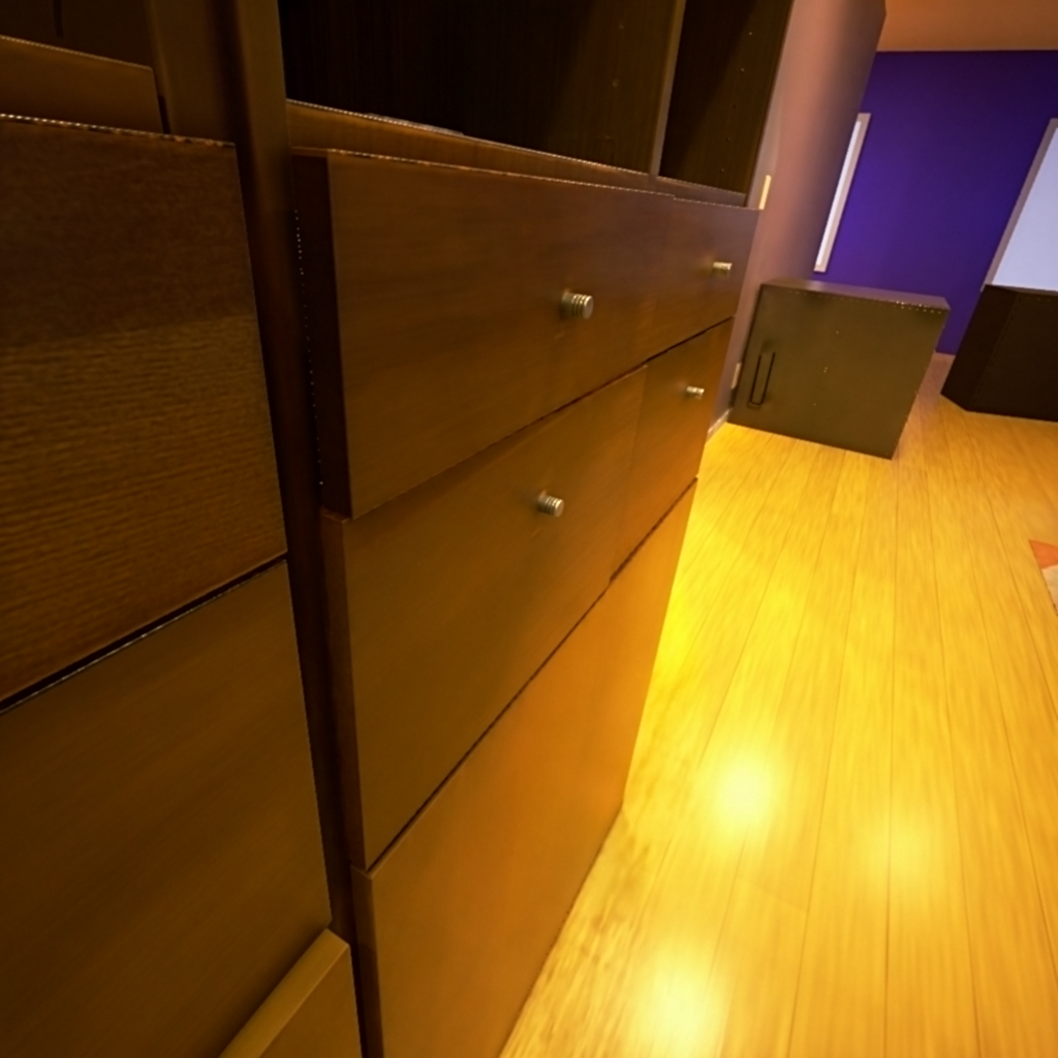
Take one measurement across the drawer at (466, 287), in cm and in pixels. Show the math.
Actual size: about 12.2 cm
Opposite edges: (442, 471), (482, 169)
Size in pixels = sqrt((482 - 442)^2 + (471 - 169)^2) = 305 px
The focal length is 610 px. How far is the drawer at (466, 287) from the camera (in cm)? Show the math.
Depth = focal length * actual size / size in pixels = 610 * 12.2 / 305 = 24.4 cm
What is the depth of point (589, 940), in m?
1.01
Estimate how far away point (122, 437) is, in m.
0.15
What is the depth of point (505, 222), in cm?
26.5
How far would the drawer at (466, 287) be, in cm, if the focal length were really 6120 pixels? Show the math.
Depth = focal length * actual size / size in pixels = 6120 * 12.2 / 305 = 244.8 cm
